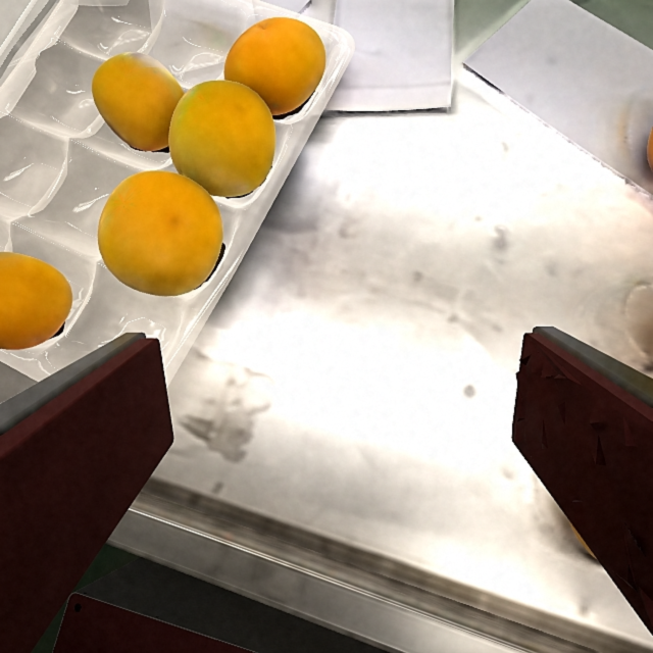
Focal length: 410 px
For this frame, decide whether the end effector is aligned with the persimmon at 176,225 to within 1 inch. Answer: no
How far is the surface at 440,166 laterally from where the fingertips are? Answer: Compared with the fingertips, the surface at 440,166 sits off to the side by 2.0 inches to the right.
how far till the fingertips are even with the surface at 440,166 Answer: The gripper's remaining advance to be level with the surface at 440,166 is 5.9 inches.
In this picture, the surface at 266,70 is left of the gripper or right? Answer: Horizontally, the surface at 266,70 is offset from the gripper to the left.
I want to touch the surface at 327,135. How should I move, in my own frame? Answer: Seen from the gripper's frame, the fingertips reach the surface at 327,135 by moving 0.2 inches to the left, 2.6 inches up and 6.6 inches forward.
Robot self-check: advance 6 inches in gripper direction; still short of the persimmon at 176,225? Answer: no
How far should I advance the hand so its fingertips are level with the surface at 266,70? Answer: In the pointing direction, the distance still to close between the jaws and the surface at 266,70 is 5.4 inches.
